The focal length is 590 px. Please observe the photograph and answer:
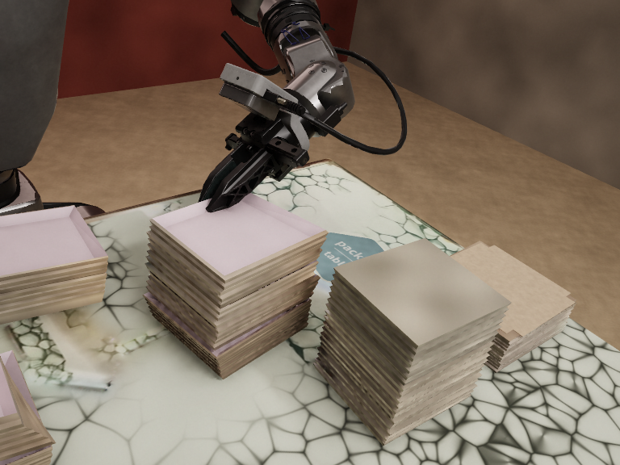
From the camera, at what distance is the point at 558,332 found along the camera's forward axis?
0.630 m

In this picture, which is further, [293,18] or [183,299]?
[293,18]

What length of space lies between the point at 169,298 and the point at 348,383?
0.563ft

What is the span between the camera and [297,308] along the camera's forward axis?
549 mm

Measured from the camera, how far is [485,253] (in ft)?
2.183

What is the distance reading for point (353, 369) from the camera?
48.6 centimetres

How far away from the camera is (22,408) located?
0.391 metres

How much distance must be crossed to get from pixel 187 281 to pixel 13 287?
0.524 feet

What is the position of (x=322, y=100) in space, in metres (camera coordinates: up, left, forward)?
(0.128, -0.012, 0.568)

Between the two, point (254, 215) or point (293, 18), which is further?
point (293, 18)

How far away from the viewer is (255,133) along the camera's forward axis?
533 millimetres

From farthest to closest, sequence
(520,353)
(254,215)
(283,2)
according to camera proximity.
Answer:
(283,2)
(520,353)
(254,215)

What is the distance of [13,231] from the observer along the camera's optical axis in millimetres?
571

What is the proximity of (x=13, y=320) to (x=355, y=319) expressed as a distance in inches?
12.29

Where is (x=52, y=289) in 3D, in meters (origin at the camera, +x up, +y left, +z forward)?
(-0.052, 0.235, 0.534)

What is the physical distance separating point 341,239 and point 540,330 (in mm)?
253

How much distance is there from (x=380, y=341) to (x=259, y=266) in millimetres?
113

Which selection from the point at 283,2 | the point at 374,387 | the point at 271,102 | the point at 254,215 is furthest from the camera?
the point at 283,2

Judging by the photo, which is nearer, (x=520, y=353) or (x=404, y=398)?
(x=404, y=398)

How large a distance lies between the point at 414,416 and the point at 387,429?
0.095 ft

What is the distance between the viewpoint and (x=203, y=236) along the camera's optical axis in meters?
0.502

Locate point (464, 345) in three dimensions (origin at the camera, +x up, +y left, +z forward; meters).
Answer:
(-0.090, -0.123, 0.465)

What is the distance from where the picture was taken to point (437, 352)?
1.444 feet
